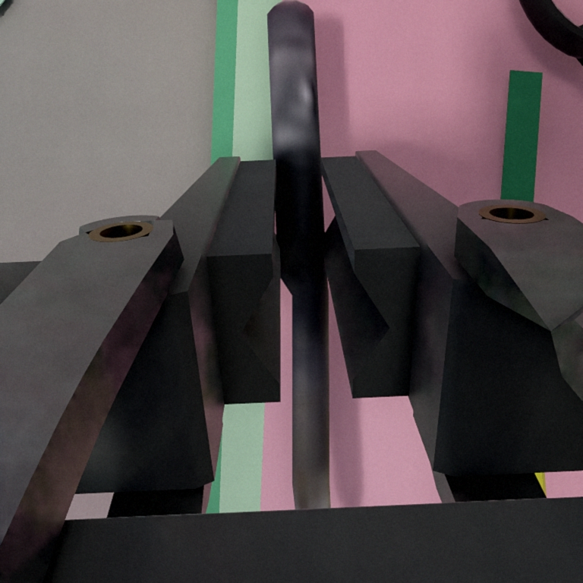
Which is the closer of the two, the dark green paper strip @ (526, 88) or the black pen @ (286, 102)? It looks like the black pen is nearer.
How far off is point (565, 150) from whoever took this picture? The camera is 13.8 cm from point (565, 150).
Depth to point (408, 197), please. About 7.3 cm from the camera.
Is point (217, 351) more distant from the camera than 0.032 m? yes
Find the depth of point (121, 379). I'd say 3.3 cm.
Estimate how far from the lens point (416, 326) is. 6.1 cm or so.
